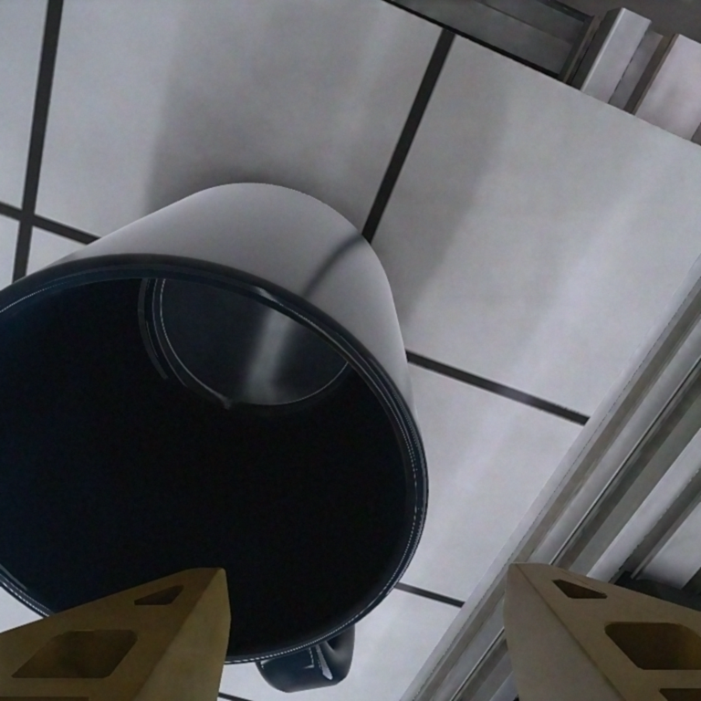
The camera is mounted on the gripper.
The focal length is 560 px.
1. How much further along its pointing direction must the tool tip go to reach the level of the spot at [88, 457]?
0.047 meters
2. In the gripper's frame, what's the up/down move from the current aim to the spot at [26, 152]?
0.065 meters up
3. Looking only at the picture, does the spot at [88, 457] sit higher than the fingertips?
yes
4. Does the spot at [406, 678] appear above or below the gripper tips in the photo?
below
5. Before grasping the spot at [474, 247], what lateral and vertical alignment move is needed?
0.036 meters right, then 0.037 meters up
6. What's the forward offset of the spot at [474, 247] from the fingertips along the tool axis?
0.101 meters
